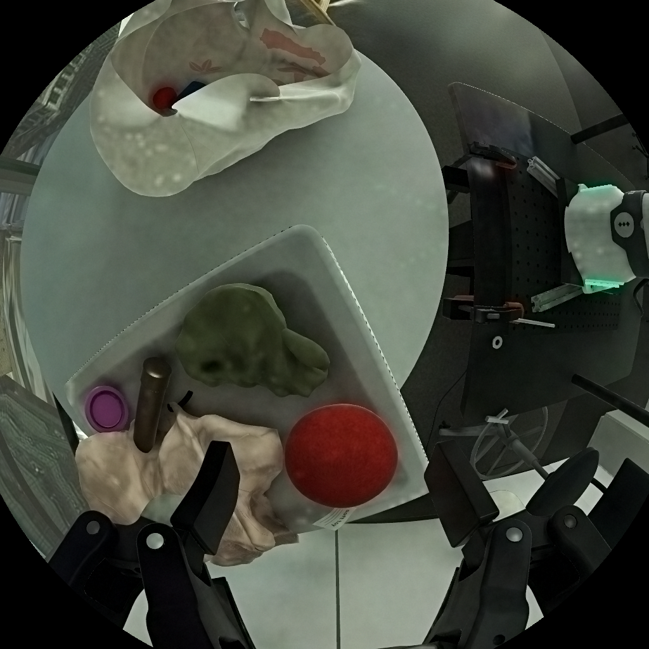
<question>Estimate depth: the white bag at pixel [161, 153]. (Unit: inches)</question>
<answer>5.3</answer>
<question>Estimate depth: pixel [108, 495]. (Unit: inches)</question>
<answer>4.8</answer>
<question>Estimate depth: pixel [260, 274]. (Unit: inches)</question>
<answer>6.0</answer>
<question>Estimate depth: pixel [222, 362]. (Unit: inches)</question>
<answer>5.8</answer>
